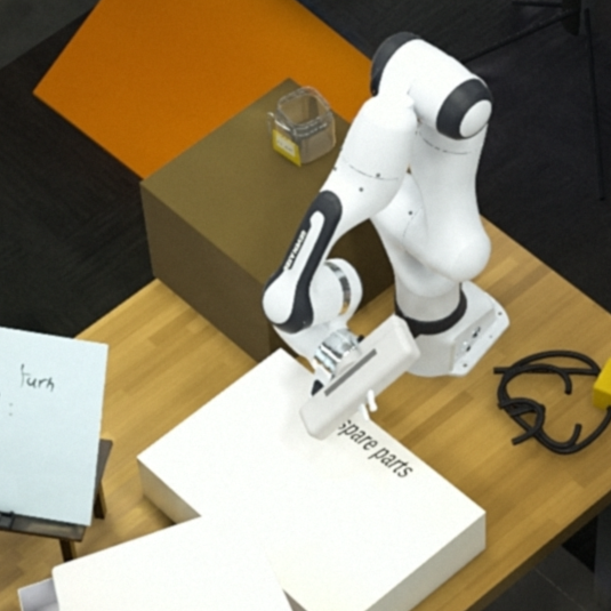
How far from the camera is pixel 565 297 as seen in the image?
4878 mm

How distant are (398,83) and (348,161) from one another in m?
0.146

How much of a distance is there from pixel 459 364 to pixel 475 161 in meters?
0.482

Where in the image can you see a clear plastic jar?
(295, 141)

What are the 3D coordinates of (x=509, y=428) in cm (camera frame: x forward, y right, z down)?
(470.2, 35.6, 21.5)

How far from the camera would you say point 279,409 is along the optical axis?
15.147 feet

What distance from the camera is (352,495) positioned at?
177.10 inches

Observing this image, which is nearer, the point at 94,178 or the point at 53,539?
the point at 53,539

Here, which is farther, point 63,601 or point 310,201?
point 310,201

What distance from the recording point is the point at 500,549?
179.00 inches

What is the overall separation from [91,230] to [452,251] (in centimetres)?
167.7

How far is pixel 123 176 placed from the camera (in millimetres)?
6087

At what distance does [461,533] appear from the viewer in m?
4.448

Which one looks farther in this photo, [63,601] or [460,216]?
[460,216]

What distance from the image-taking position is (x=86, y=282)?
19.351 ft

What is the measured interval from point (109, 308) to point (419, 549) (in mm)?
1601

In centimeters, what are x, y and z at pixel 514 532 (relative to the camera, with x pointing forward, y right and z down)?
(456.7, 35.4, 38.5)

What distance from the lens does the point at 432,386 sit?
187.73 inches

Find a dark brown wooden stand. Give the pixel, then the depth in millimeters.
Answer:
(42, 528), 4395 millimeters
